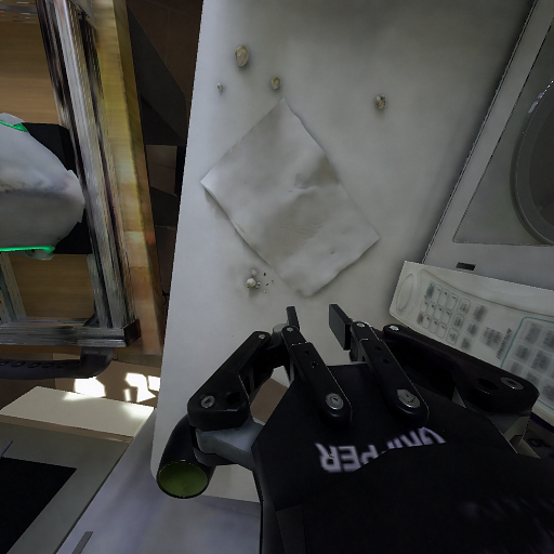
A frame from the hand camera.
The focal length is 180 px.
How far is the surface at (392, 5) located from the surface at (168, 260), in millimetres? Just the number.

1179

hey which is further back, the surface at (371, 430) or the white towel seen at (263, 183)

white towel seen at (263, 183)

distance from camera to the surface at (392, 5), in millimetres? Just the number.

260

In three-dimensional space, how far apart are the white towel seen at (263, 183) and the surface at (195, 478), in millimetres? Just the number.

549

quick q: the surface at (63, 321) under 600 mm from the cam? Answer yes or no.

yes

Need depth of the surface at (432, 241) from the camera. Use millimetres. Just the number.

318

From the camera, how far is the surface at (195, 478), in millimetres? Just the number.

345

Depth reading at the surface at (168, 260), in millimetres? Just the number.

1080

